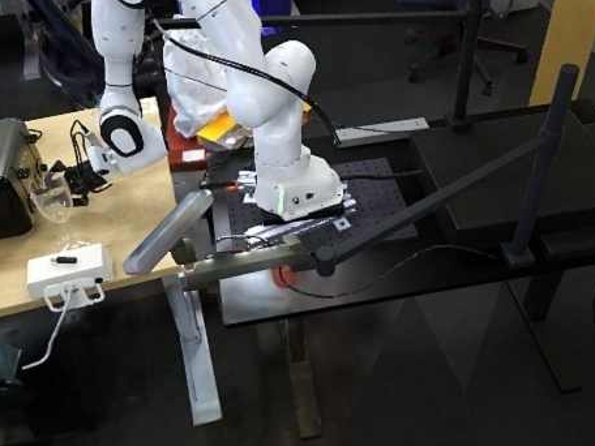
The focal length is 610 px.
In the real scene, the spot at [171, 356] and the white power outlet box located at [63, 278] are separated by 0.8 m, point to point.
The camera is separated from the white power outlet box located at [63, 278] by 1.4 m.
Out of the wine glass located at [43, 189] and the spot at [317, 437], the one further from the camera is the spot at [317, 437].
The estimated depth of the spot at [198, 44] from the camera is 2.1 m.
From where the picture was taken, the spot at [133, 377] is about 2.1 m away.
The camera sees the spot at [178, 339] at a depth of 2.2 m.
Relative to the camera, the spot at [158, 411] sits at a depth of 2.0 m.
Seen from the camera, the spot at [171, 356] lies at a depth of 2.2 m.
